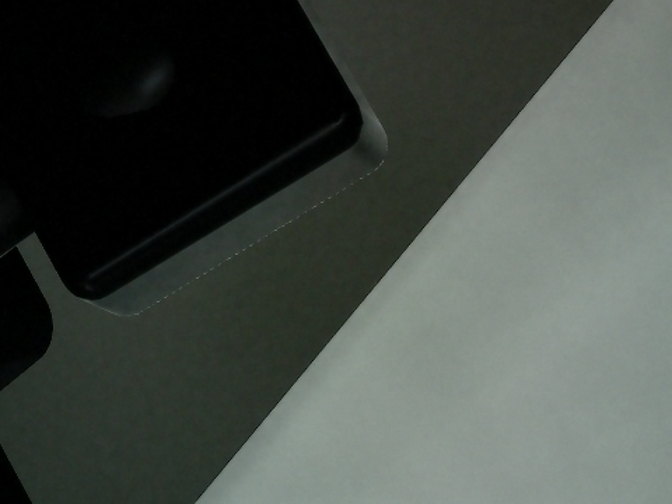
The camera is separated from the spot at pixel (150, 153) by 15 inches.
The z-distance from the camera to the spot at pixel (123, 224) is 15 inches.
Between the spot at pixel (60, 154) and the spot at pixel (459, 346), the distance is 9 inches.
